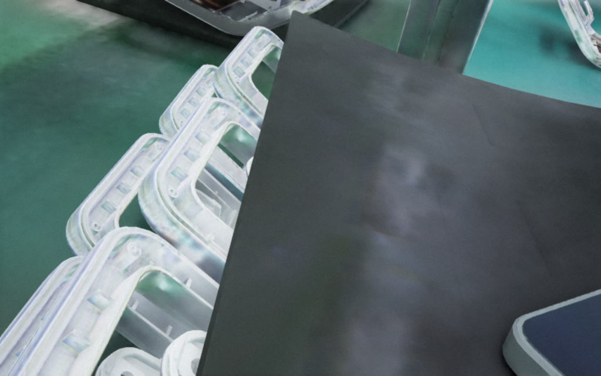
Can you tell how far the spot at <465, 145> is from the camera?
9.6 inches.
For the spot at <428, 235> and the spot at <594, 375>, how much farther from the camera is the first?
1.9 inches.
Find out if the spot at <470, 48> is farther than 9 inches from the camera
Yes.
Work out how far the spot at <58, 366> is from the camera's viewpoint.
4.9 inches.
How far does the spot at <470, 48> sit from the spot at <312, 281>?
9.2 inches.
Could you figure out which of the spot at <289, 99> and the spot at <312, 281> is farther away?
The spot at <289, 99>.
